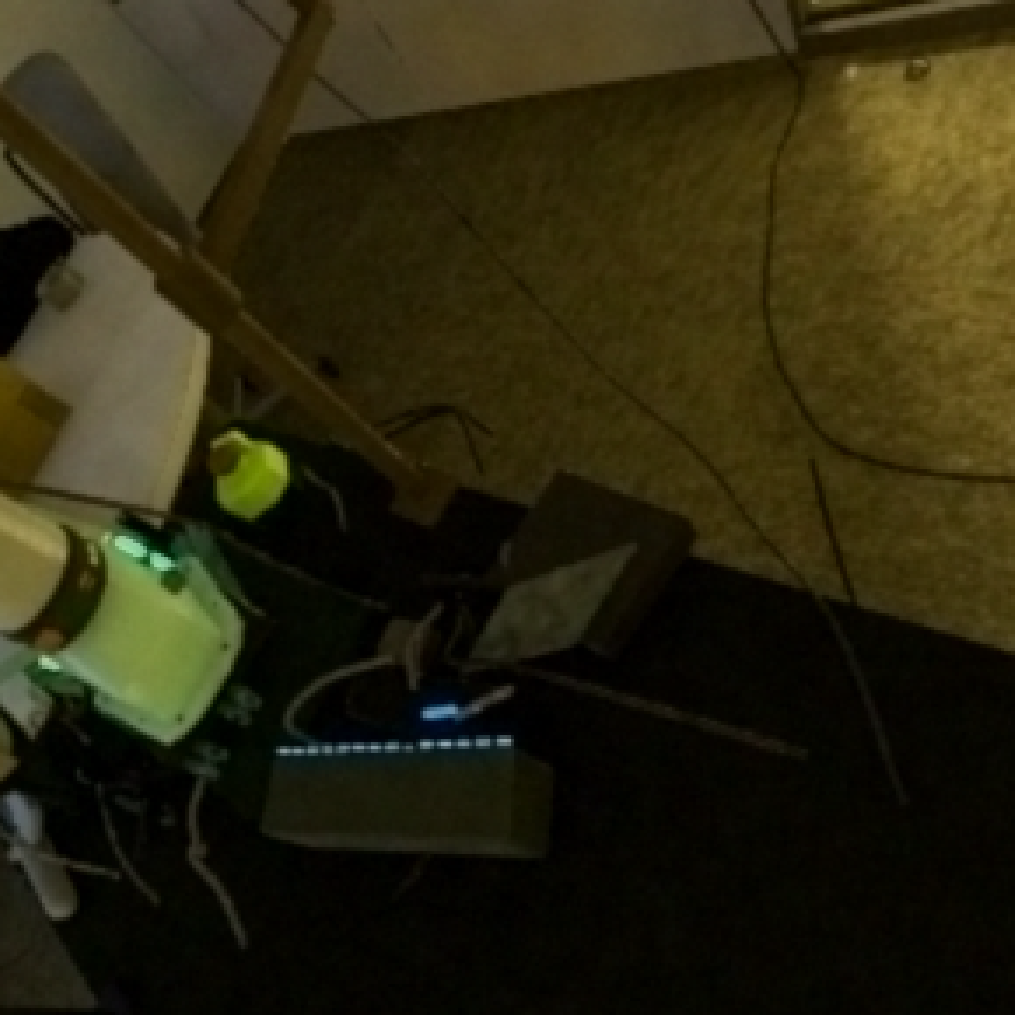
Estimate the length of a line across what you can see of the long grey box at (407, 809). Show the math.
True span ≈ 7.3 cm
Edge pixels: (406, 850), (410, 749)
Span in pixels = √((410 - 406)² + (850 - 749)²) = 101 px
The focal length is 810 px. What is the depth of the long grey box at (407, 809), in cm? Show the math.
Depth = focal length · true span / span in pixels = 810 · 7.3 / 101 = 58.5 cm
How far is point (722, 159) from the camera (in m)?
1.771
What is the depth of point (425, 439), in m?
1.970
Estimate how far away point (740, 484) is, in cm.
143.4
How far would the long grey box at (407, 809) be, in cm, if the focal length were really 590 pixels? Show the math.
Depth = focal length · true span / span in pixels = 590 · 7.3 / 101 = 42.6 cm
